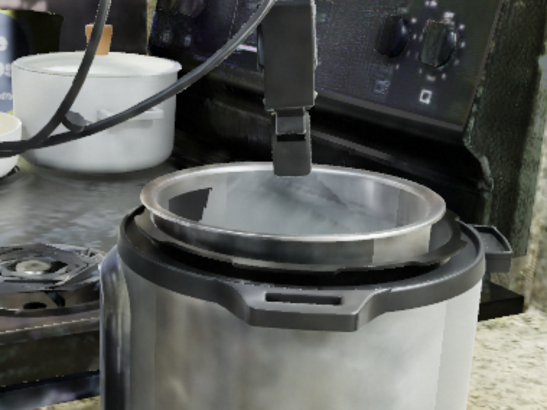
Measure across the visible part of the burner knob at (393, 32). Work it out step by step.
Actual span ≈ 4.3 cm
Opposite edges: (388, 56), (398, 15)
Span in the image = sqrt((398 - 388)^2 + (56 - 15)^2) = 42 px
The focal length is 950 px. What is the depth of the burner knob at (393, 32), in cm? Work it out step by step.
Distance from the camera = focal length * actual span / span in the image = 950 * 4.3 / 42 = 97.3 cm
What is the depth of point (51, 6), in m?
1.611
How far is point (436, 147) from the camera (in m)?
1.002
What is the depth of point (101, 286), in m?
0.606
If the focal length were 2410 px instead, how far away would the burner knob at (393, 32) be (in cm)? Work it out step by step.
Distance from the camera = focal length * actual span / span in the image = 2410 * 4.3 / 42 = 246.7 cm
